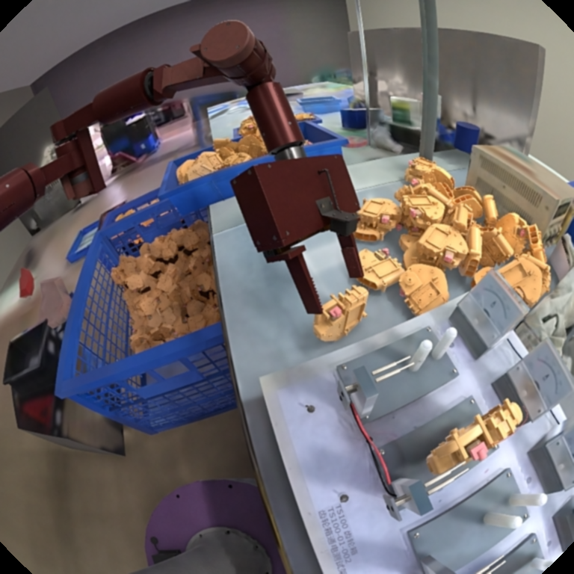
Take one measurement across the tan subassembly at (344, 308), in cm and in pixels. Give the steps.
Actual size ≈ 8.9 cm
Opposite edges: (316, 336), (365, 289)
Apparent size = √((365 - 316)² + (336 - 289)²) = 68 px
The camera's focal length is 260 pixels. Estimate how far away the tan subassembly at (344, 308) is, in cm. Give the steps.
Depth = focal length × actual size / apparent size = 260 × 8.9 / 68 = 34.0 cm
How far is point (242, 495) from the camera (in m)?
0.564
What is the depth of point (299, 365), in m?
0.286
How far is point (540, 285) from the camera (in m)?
0.273
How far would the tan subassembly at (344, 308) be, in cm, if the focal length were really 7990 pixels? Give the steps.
Depth = focal length × actual size / apparent size = 7990 × 8.9 / 68 = 1045.8 cm
